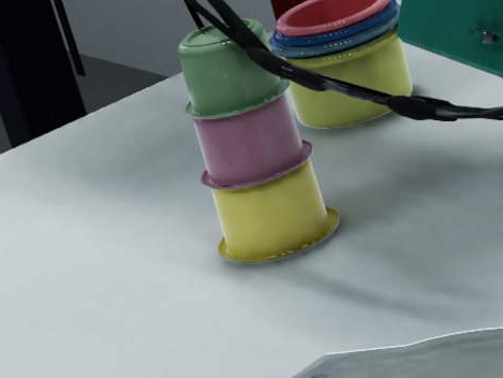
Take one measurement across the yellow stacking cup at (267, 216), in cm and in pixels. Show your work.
Real span ≈ 5.3 cm
Endpoints: (223, 231), (322, 199)
Apparent span = √((322 - 223)² + (231 - 199)²) = 104 px
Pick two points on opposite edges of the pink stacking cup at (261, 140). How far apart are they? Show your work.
Real span ≈ 4.9 cm
Endpoints: (204, 157), (297, 131)
Apparent span = √((297 - 204)² + (157 - 131)²) = 97 px
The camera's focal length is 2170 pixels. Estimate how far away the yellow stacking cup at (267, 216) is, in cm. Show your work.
Distance = focal length × real span / apparent span = 2170 × 5.3 / 104 = 110.6 cm
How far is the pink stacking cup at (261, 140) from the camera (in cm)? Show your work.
Distance = focal length × real span / apparent span = 2170 × 4.9 / 97 = 109.6 cm
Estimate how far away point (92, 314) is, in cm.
110.5
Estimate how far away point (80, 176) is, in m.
1.315
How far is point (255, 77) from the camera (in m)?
1.080
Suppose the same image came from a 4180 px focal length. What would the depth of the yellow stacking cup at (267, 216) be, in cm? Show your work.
Distance = focal length × real span / apparent span = 4180 × 5.3 / 104 = 213.0 cm
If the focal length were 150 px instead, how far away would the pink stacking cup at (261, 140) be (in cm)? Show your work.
Distance = focal length × real span / apparent span = 150 × 4.9 / 97 = 7.6 cm
